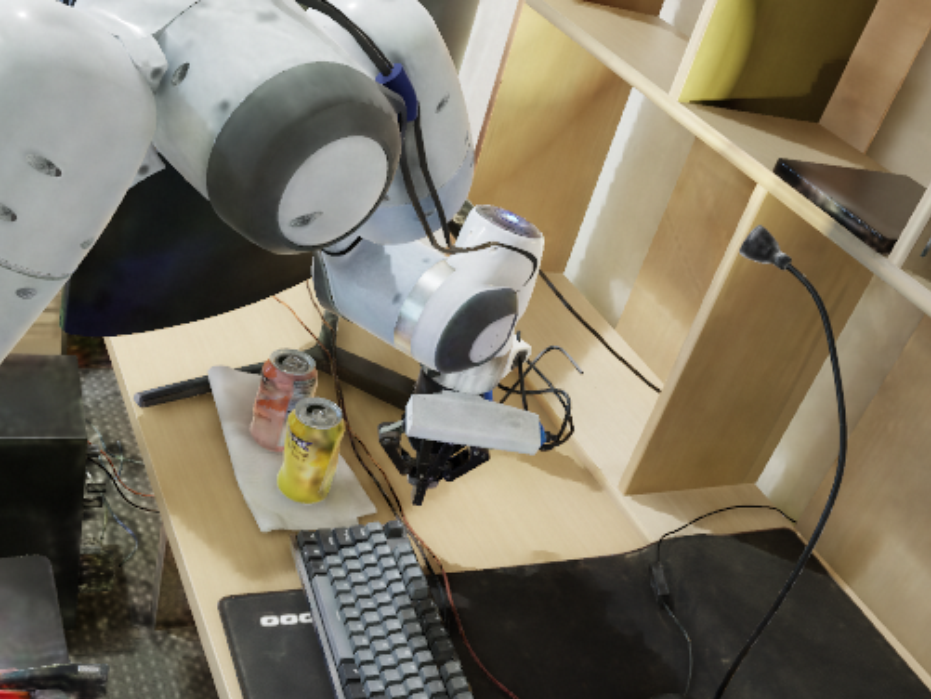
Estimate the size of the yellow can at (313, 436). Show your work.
Actual size ≈ 12.6 cm
Opposite edges: (298, 503), (322, 398)
Apparent size = √((322 − 298)² + (503 − 398)²) = 108 px
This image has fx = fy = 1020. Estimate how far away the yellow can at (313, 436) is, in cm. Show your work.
Distance = focal length × actual size ÷ apparent size = 1020 × 12.6 ÷ 108 = 119.0 cm
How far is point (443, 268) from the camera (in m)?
0.90
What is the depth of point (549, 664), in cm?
110.8
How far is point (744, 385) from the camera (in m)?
1.33
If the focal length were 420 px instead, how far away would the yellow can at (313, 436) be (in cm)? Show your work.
Distance = focal length × actual size ÷ apparent size = 420 × 12.6 ÷ 108 = 49.0 cm
